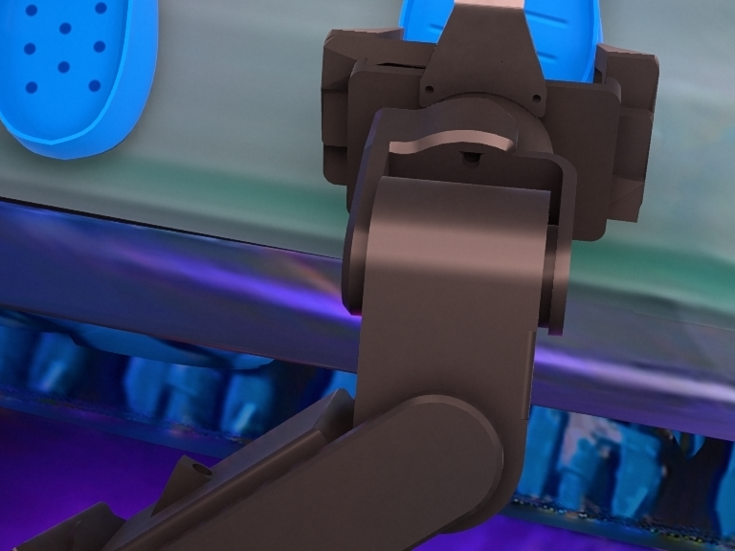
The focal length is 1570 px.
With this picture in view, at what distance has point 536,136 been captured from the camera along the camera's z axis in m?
0.576

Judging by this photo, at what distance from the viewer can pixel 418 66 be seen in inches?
23.22

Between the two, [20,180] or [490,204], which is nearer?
[490,204]

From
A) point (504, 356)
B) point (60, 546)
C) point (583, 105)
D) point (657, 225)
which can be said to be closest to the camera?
point (504, 356)

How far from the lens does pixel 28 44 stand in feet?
2.330

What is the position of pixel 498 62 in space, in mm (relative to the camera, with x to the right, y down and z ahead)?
(48, -78, 575)

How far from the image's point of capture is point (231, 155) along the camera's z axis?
717 mm

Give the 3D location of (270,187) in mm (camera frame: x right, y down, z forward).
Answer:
(-44, -40, 713)

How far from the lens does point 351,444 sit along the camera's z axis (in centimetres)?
50.6

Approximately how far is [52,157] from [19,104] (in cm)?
2.8

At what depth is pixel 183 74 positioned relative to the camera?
0.727 m

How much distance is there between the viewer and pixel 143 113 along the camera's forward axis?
725mm

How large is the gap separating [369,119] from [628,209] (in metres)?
0.110

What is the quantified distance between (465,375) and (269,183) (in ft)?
0.755

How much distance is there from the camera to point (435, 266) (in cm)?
50.5

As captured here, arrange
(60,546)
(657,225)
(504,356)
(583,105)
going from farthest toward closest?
(657,225)
(583,105)
(60,546)
(504,356)

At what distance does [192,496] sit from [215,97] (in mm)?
243

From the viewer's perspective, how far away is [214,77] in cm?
72.5

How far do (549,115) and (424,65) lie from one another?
2.03 inches

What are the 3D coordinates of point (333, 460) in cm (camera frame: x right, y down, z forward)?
(-1.1, 6.0, 50.7)

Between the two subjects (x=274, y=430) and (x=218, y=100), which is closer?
(x=274, y=430)

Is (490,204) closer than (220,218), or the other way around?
(490,204)

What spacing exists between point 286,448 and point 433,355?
58mm
